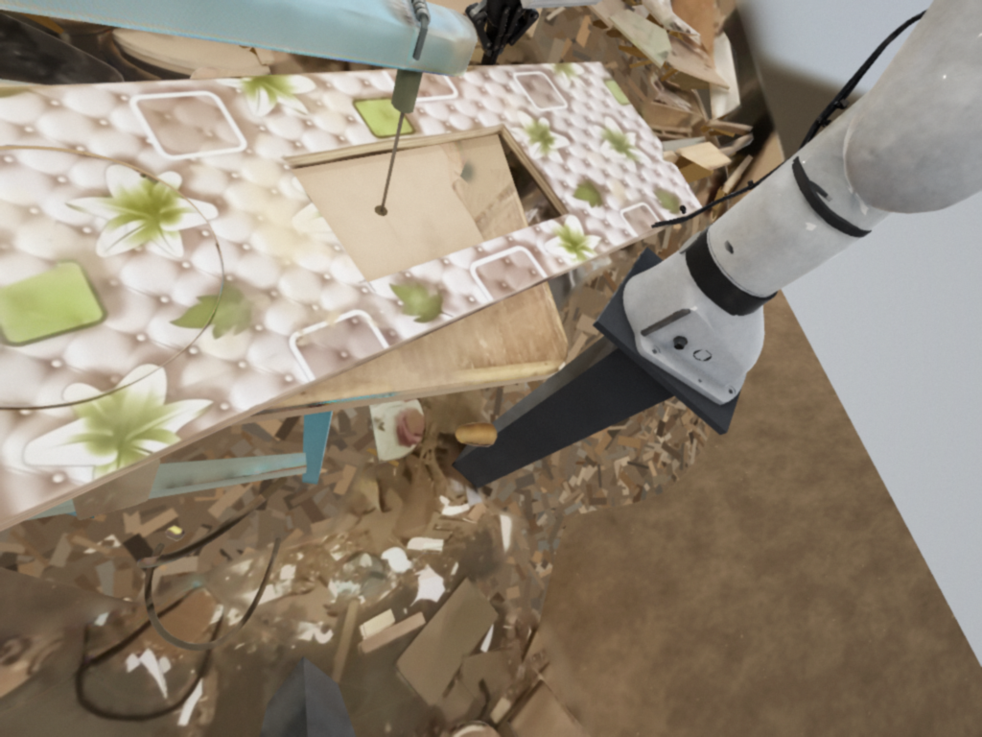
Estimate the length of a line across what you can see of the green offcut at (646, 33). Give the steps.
Real size: about 20.0 cm
Edge pixels: (622, 11), (668, 54)
Apparent size = sqrt((668 - 622)^2 + (54 - 11)^2) = 63 px
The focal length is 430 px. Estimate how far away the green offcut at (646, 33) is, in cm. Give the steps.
Depth = focal length * real size / apparent size = 430 * 20.0 / 63 = 136.5 cm
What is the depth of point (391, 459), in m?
1.251
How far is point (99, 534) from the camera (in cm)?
105.5
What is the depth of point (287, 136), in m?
0.505
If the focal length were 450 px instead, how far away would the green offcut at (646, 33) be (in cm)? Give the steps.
Depth = focal length * real size / apparent size = 450 * 20.0 / 63 = 142.9 cm
